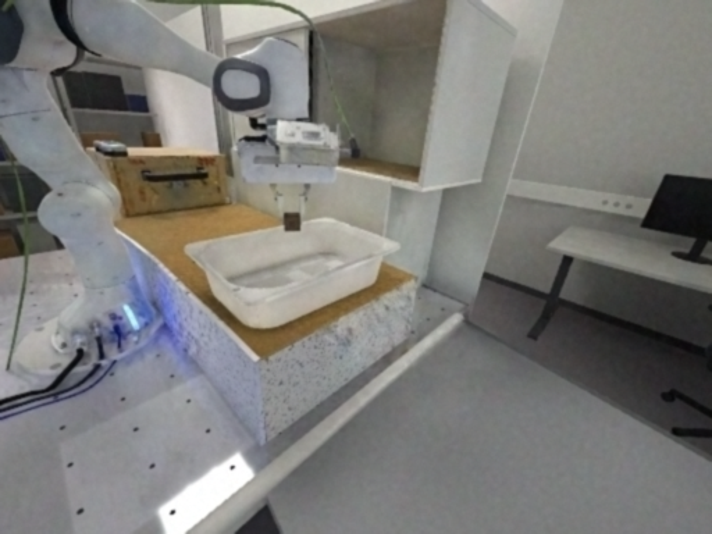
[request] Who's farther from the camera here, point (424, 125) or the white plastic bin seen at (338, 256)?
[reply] point (424, 125)
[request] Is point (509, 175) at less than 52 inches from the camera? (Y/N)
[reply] Y
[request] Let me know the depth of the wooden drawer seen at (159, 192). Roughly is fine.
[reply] 46 inches
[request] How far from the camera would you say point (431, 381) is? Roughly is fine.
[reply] 29 inches
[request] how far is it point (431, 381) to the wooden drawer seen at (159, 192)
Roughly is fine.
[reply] 47 inches
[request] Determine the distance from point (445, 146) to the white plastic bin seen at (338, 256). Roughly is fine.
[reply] 16 inches
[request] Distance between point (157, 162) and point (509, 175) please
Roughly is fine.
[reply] 49 inches
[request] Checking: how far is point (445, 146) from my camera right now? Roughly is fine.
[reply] 29 inches
